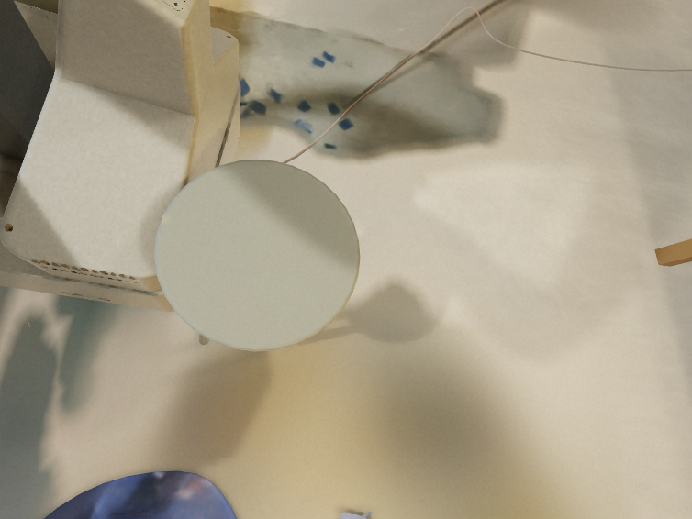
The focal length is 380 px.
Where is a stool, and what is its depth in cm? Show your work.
Position in the image: (283, 252)
Opposite edges: (168, 299), (347, 209)
Apparent size = sqrt((347 - 168)^2 + (299 - 209)^2) = 200 px
True size ≈ 26.5 cm
Depth = focal length * true size / apparent size = 380 * 26.5 / 200 = 50.4 cm
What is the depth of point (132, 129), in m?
0.489
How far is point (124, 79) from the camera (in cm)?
44.7
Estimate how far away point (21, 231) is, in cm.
49.4
